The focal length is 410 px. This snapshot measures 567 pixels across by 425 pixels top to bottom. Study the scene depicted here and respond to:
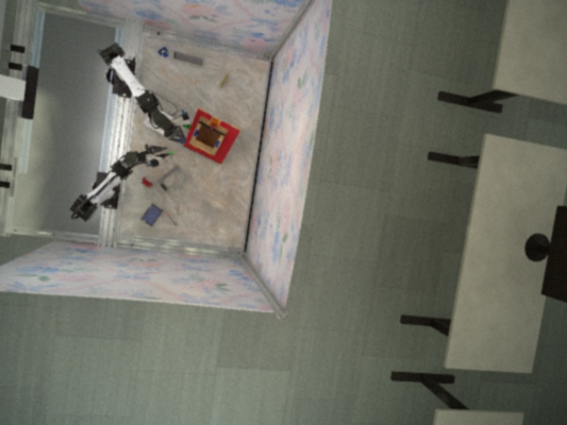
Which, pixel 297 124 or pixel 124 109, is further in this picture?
pixel 124 109

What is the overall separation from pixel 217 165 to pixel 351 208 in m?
1.397

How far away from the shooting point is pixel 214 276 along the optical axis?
1891 millimetres

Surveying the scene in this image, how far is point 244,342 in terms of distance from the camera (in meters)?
3.224

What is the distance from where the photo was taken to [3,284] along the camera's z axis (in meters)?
1.343

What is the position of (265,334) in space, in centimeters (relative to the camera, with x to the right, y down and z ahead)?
(-14.6, 97.3, 325.7)

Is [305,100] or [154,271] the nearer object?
[305,100]

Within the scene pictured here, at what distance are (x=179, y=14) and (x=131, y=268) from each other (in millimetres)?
1240

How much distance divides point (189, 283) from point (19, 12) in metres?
1.661

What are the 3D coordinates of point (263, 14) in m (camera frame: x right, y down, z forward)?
(-0.094, -0.910, 1.870)

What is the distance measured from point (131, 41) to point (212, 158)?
2.464 ft

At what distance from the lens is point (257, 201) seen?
91.74 inches

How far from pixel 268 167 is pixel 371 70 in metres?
1.629

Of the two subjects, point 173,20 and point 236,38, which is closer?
point 173,20

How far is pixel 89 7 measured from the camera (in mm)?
2084

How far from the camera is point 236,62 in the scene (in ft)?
7.531

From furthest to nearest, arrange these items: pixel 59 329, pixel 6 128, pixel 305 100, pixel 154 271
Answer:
pixel 59 329 → pixel 6 128 → pixel 154 271 → pixel 305 100

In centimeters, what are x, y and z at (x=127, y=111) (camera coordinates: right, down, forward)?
(-84.8, -55.0, 218.8)

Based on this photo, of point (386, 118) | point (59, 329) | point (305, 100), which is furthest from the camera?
point (386, 118)

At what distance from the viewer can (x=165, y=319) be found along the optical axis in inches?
120.92

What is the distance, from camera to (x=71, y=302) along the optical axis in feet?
9.555

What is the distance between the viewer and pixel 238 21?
6.520 ft

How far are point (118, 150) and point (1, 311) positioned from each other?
1618mm
